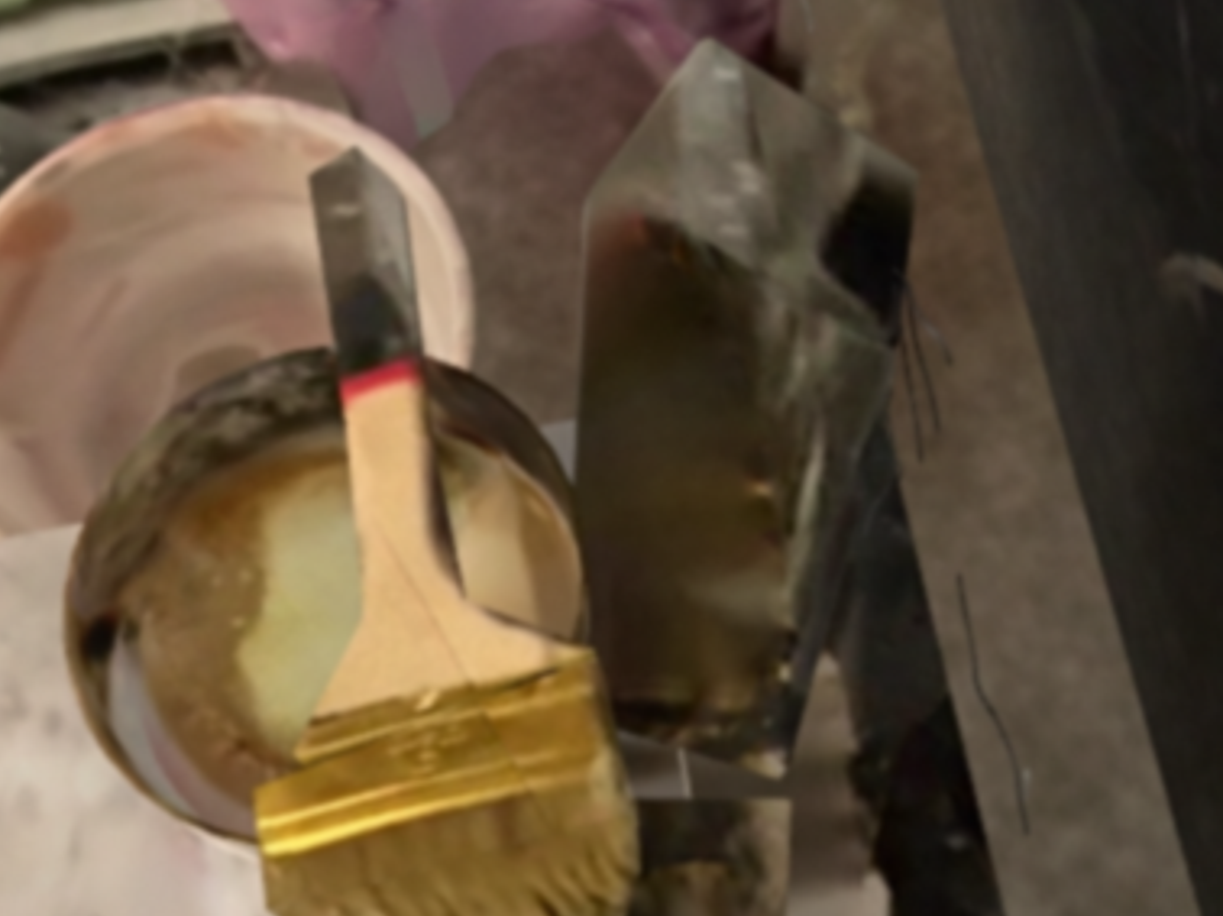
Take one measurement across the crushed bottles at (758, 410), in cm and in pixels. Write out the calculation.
Actual span ≈ 10.2 cm
Endpoints: (576, 388), (883, 426)
Apparent span = √((883 - 576)² + (426 - 388)²) = 309 px
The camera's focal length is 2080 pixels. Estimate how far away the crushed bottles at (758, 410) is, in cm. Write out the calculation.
Depth = focal length × actual span / apparent span = 2080 × 10.2 / 309 = 68.7 cm
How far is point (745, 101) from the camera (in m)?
0.699
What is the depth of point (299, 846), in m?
0.546
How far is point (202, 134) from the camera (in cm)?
105.0
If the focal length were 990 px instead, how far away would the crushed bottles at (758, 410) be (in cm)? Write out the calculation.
Depth = focal length × actual span / apparent span = 990 × 10.2 / 309 = 32.7 cm
